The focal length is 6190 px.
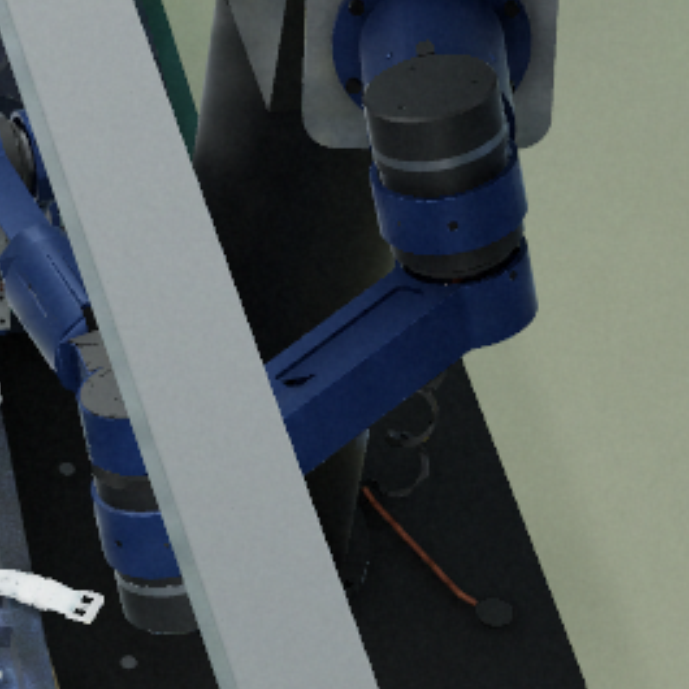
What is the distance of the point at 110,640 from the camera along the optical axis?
4.63 m

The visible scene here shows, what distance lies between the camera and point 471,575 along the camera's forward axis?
472.1cm

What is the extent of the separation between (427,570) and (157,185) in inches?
58.74

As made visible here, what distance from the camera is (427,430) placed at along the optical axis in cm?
465.0

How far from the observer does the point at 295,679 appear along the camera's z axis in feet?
9.97

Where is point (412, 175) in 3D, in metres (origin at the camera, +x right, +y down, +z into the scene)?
(0.041, -0.103, 3.783)

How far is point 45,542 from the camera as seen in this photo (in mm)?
4693

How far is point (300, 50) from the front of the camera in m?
4.11

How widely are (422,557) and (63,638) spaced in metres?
0.29

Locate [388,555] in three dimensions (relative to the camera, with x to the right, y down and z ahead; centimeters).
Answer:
(3.4, 16.0, 472.5)

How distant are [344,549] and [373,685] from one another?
163.3 centimetres

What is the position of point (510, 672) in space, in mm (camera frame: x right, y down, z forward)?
(125, 246, 4660)

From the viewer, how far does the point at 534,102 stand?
403.3cm

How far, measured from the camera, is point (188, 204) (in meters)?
3.25

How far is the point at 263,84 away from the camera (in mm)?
4149
